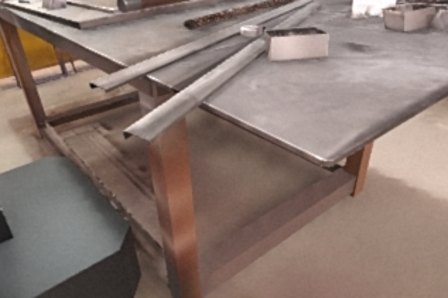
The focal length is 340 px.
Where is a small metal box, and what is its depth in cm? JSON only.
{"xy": [284, 41], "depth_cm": 57.6}
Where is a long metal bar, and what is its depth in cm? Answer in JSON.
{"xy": [147, 129], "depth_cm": 37.3}
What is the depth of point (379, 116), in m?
0.393
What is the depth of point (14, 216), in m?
0.994
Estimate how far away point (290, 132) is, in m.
0.371
